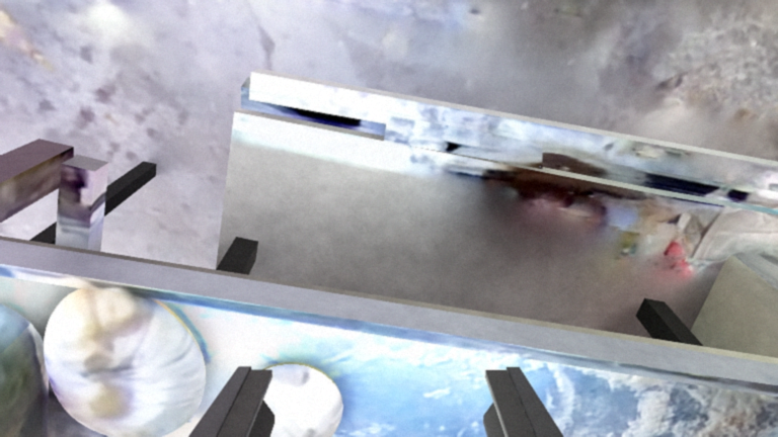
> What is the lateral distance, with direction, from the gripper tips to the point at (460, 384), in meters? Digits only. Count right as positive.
0.058
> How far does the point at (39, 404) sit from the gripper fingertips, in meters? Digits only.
0.321
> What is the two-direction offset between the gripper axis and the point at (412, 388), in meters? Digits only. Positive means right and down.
[0.022, 0.114]
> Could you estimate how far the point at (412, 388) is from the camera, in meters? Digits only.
0.406
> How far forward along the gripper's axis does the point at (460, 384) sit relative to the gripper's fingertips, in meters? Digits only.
0.182
